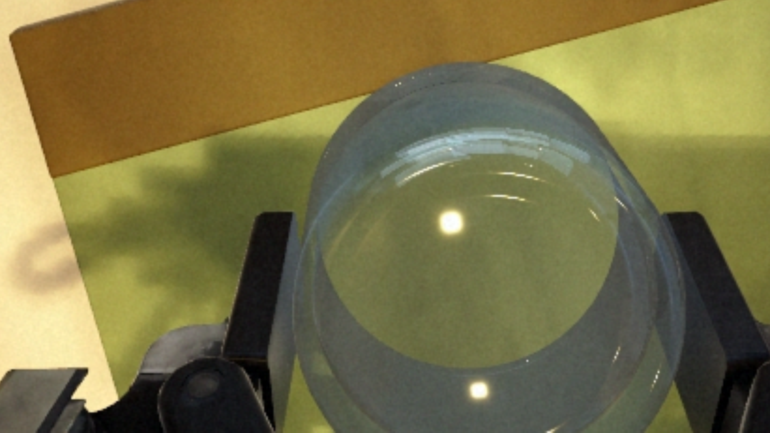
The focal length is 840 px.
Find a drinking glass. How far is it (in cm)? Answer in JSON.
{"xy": [510, 308], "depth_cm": 12.7}
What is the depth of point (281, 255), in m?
0.14
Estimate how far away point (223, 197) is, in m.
0.21
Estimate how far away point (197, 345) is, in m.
0.12
